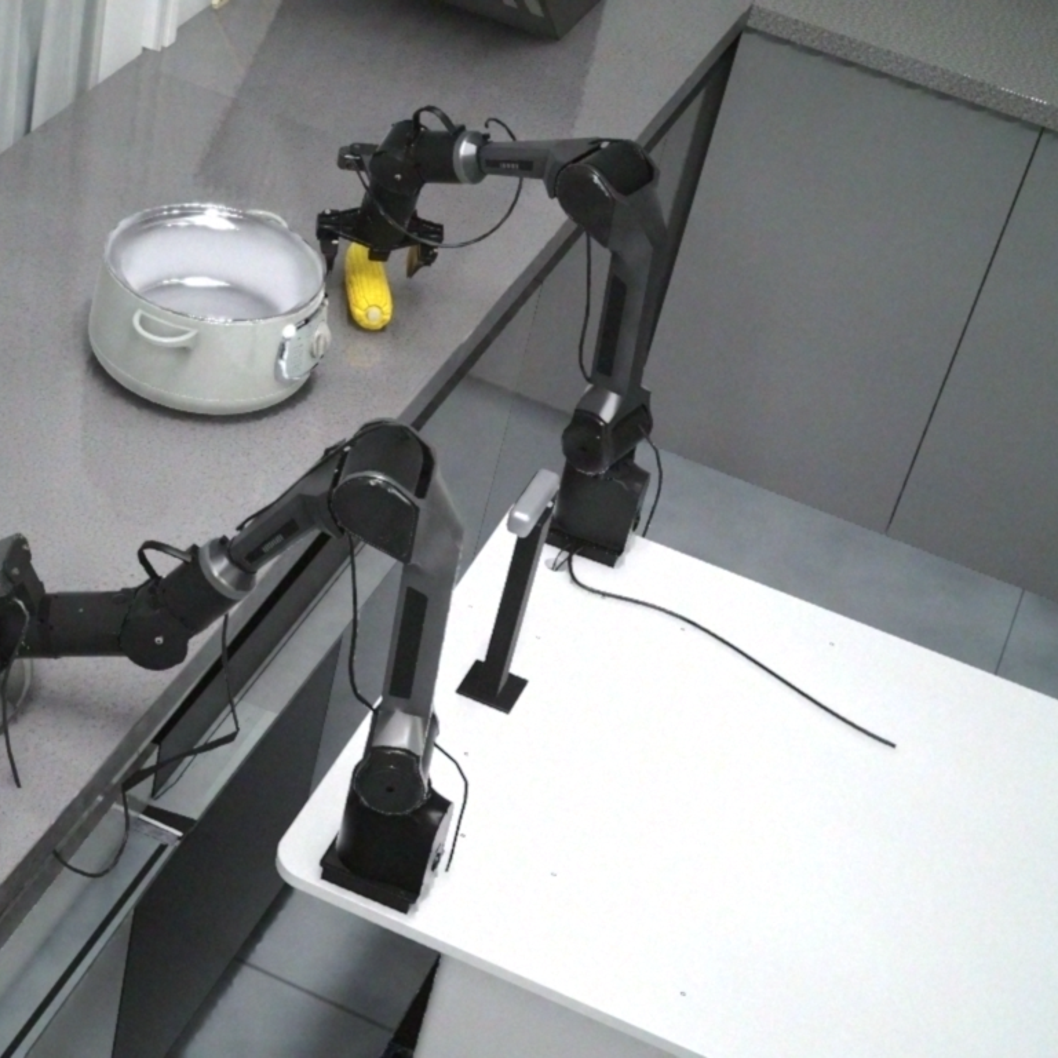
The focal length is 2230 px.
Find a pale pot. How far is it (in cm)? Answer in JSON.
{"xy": [157, 312], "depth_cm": 228.1}
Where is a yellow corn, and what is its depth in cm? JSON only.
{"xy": [368, 298], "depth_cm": 253.1}
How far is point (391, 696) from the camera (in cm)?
188.1
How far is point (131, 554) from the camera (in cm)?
216.4
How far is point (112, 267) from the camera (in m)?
2.32
